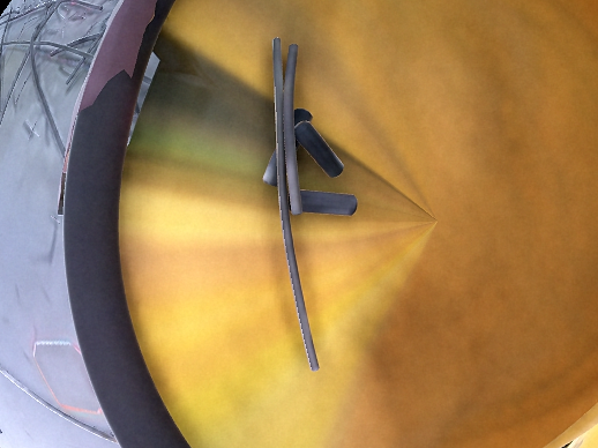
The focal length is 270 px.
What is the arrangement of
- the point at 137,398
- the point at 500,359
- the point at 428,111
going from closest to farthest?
the point at 137,398
the point at 500,359
the point at 428,111

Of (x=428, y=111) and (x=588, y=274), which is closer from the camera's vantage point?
(x=588, y=274)

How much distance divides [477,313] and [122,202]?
149 millimetres

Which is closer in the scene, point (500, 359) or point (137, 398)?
point (137, 398)

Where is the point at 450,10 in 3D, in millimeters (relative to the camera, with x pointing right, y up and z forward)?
(66, 99, 82)

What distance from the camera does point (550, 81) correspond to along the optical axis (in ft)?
0.228

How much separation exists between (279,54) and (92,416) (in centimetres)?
25.6

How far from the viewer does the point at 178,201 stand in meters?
0.095

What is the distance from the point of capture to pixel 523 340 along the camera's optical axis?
76 mm

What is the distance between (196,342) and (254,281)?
0.034m

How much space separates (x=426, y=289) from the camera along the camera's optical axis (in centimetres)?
11.0

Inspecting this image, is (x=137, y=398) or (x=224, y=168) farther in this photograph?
(x=224, y=168)

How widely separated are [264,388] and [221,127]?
0.101 m

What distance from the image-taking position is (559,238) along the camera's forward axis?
0.077 m

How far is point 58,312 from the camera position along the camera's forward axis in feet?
0.401

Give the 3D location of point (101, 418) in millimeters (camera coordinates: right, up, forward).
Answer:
(-151, -138, 123)

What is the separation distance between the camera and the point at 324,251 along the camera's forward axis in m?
0.113

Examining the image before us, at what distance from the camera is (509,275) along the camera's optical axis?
9.2 cm

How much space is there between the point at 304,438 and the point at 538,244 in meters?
0.126

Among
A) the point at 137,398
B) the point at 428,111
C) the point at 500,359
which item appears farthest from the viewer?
the point at 428,111

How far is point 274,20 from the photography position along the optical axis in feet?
0.294

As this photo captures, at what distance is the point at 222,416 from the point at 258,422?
1.3cm

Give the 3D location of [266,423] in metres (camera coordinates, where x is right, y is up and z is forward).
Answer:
(-0.014, -0.070, 0.077)
